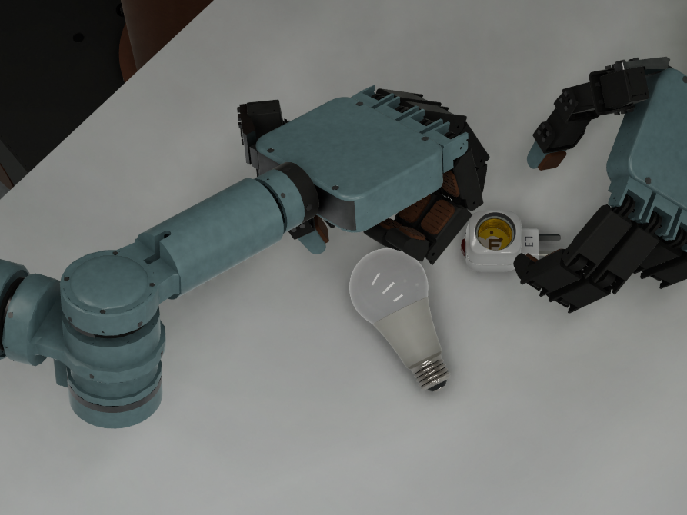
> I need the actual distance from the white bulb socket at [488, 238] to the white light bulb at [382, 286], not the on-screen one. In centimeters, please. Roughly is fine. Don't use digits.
eleven centimetres
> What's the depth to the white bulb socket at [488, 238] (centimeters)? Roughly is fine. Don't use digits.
one hundred fifty-seven centimetres
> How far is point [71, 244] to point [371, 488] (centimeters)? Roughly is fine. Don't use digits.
thirty-one centimetres
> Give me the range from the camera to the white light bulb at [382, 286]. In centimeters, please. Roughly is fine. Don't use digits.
one hundred fifty-one centimetres
